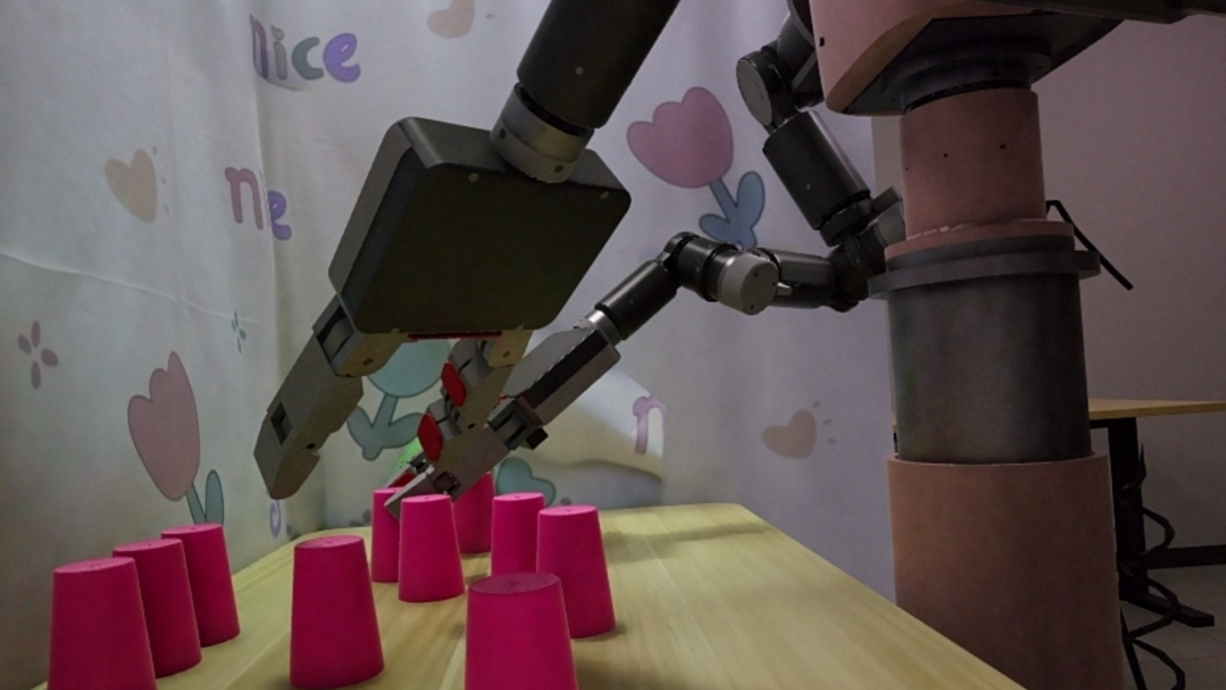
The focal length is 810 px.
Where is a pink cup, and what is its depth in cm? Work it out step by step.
Pixel: (522, 628)
Edges: (465, 667), (574, 667)
Size in pixels = 574 - 465 = 109 px
Real size: about 4.9 cm
Depth = focal length * real size / size in pixels = 810 * 4.9 / 109 = 36.4 cm
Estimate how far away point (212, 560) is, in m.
0.61
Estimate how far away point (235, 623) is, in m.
0.62
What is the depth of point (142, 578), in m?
0.54
